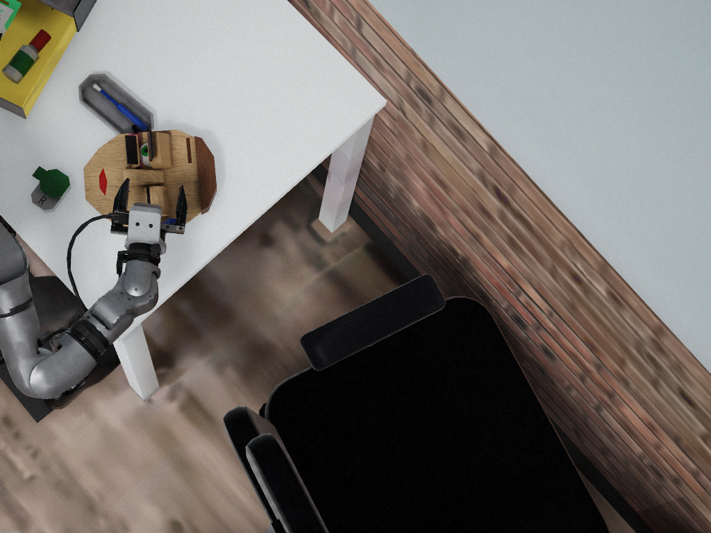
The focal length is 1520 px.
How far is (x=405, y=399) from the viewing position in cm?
278.0

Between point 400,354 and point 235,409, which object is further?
point 400,354

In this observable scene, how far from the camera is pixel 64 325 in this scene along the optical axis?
2.667m

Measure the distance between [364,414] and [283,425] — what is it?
14.9cm

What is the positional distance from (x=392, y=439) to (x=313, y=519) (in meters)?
0.742

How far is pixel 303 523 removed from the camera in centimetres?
202.5

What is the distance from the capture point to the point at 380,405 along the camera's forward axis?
2.773 m

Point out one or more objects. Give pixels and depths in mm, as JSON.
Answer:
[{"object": "dish", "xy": [120, 119], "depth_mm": 2546}, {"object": "bottle", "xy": [19, 66], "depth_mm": 2519}]

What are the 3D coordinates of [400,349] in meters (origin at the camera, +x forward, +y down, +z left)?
(2.801, 0.153, -0.082)

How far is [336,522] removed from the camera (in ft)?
8.914

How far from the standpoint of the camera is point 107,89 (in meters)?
2.556

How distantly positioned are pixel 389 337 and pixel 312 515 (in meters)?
0.809

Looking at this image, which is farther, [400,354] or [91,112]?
[400,354]

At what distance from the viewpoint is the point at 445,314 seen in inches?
111.15

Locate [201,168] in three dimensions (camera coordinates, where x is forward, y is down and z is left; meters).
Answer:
(2.490, -0.161, 0.253)

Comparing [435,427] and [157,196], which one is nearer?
[157,196]

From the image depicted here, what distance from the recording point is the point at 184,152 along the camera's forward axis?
2.503 meters

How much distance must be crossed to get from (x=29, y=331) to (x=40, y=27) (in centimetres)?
63.0
